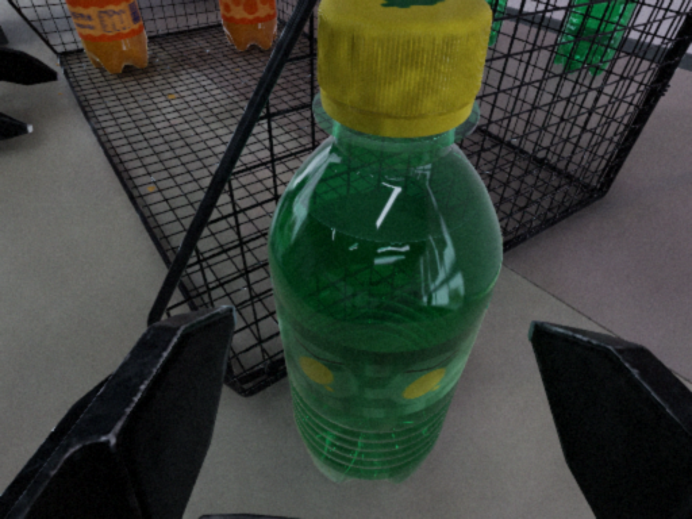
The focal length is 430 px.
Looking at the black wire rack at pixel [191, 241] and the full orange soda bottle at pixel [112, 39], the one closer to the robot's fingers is the black wire rack.
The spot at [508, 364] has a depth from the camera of 0.206 metres.
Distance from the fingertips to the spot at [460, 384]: 0.110 metres.
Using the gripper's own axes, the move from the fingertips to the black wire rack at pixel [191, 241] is 0.052 metres to the left, 0.014 metres up and 0.017 metres forward.
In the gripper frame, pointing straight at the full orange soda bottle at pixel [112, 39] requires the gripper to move up.
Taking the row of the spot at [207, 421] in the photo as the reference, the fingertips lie above it.
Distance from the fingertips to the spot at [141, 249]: 0.205 metres.
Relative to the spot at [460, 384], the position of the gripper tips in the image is higher.
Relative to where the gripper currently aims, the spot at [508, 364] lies 0.067 metres to the right and 0.073 metres down.
